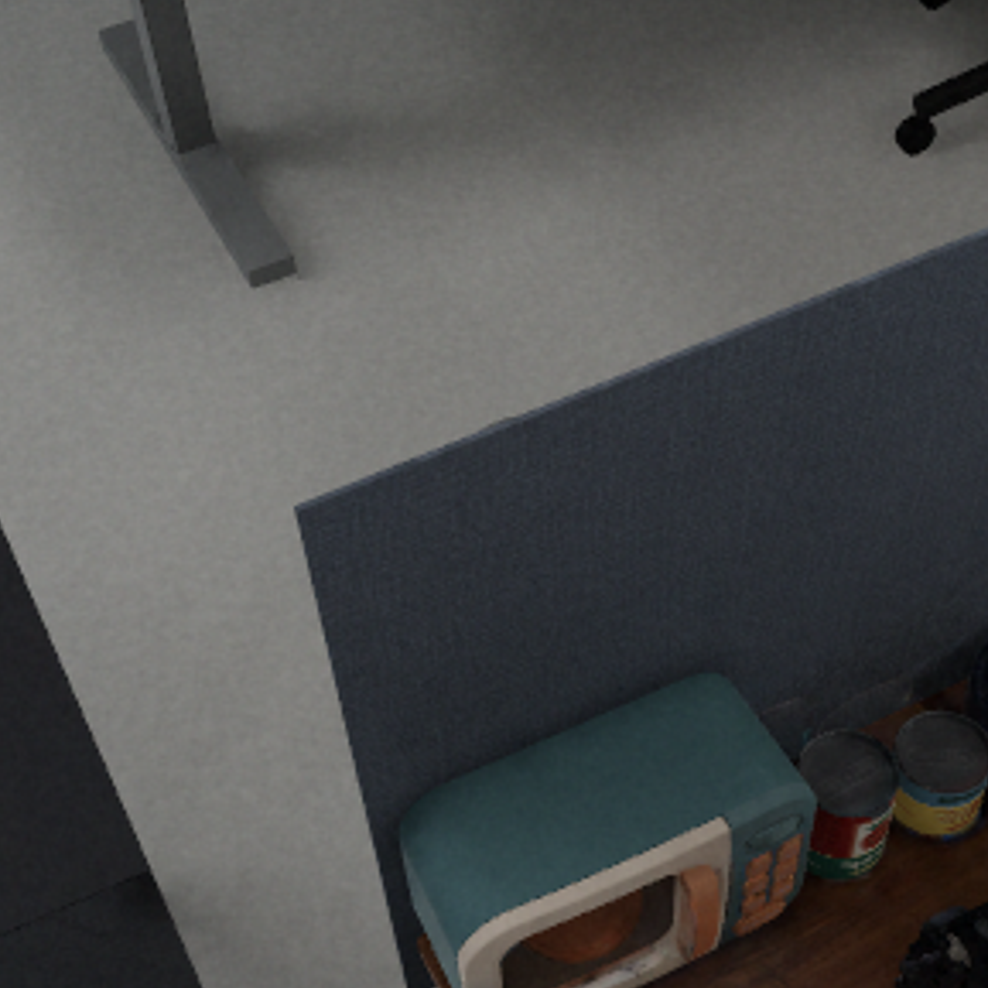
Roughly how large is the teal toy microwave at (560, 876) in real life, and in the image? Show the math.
True size: about 23.7 cm
Opposite edges: (427, 936), (796, 772)
Apparent size = sqrt((796 - 427)^2 + (936 - 772)^2) = 404 px
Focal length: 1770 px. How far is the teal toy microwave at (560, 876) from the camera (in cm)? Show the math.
Distance = focal length * true size / apparent size = 1770 * 23.7 / 404 = 103.8 cm
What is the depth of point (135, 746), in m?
2.075
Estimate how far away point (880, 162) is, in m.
2.614
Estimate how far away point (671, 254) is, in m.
2.519
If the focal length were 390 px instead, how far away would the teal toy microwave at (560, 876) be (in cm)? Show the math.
Distance = focal length * true size / apparent size = 390 * 23.7 / 404 = 22.9 cm
